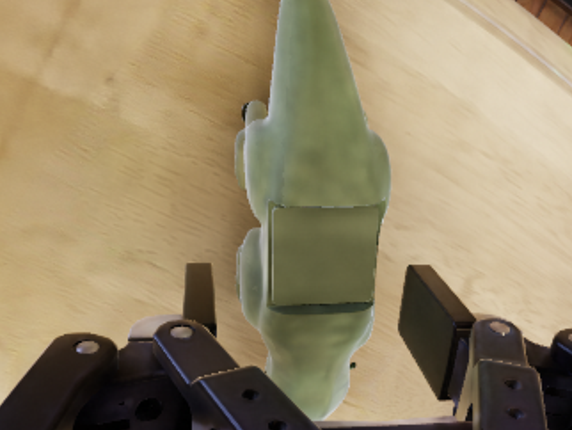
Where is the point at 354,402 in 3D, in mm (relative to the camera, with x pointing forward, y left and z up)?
(256, -31, -79)

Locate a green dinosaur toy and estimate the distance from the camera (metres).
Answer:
[322, 173], 0.163 metres

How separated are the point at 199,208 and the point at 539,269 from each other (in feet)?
0.466

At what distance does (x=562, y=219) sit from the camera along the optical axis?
0.239 meters

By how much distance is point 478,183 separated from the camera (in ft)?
0.752

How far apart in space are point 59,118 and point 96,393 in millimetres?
123

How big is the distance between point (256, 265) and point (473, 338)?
82 mm

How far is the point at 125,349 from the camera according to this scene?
121 mm

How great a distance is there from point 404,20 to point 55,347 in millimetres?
159

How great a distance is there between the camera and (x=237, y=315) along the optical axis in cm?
23.5

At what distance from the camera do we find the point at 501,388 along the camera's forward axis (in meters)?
0.099

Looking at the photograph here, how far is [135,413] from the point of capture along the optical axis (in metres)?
0.113

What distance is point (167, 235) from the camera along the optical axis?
0.723ft

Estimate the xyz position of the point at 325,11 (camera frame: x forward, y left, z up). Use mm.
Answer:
(177, -13, 60)

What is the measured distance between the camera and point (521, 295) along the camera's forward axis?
0.248 m
